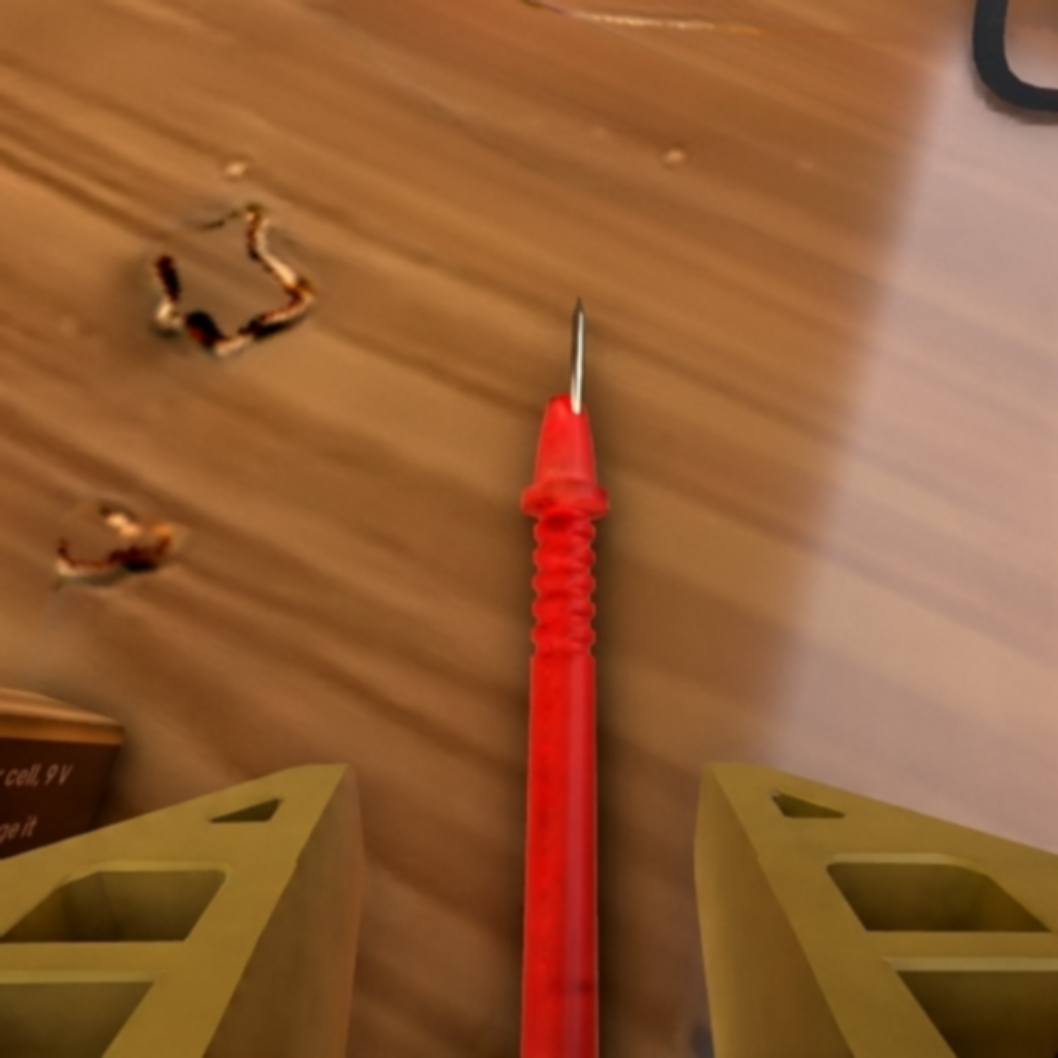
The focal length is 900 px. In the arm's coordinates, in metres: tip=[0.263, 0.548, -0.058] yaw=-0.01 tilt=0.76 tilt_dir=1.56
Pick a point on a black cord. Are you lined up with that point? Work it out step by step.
Black cord: pixel (1040, 100)
Going straight down, the gripper lands at: (529, 796)
Gap right in the image ≈ 0.077 m
Gap up in the image ≈ 0.101 m
Image right, in the arm's axes = (cos(yaw), sin(yaw)) = (cos(-0.01), sin(-0.01)) = (1.000, -0.010)
Image up, in the arm's axes = (-sin(yaw), cos(yaw)) = (0.010, 1.000)
Move = gap right × image right + gap up × image up = 0.077 × (1.000, -0.010) + 0.101 × (0.010, 1.000) = (0.078, 0.100) m
New position = tip + move = (0.263, 0.548) + (0.078, 0.100) = (0.341, 0.648) m
Length of the move = √(0.078² + 0.100²) = 0.127 m
Lined up (within 0.02 m)? 0.127 ≥ 0.02, so no
